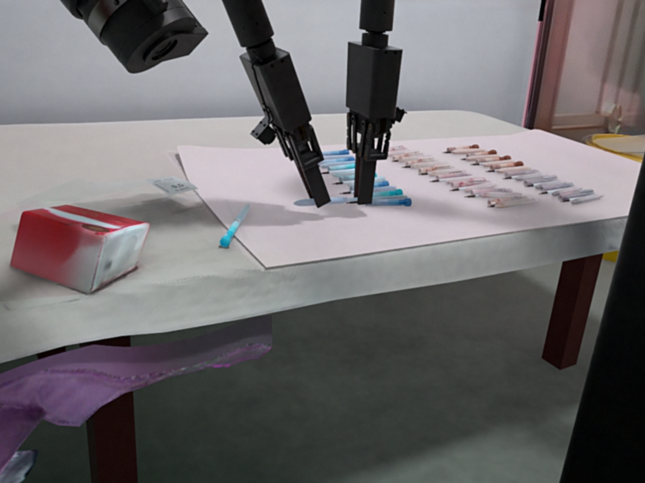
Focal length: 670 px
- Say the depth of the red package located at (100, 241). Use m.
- ~0.717 meters.
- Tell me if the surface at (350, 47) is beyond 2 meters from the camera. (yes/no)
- No.
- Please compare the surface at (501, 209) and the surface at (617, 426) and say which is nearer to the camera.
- The surface at (617, 426).
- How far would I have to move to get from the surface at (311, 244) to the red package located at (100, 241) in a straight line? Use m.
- ~0.290 meters.
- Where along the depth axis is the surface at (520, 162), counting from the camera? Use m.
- ~1.331 meters.
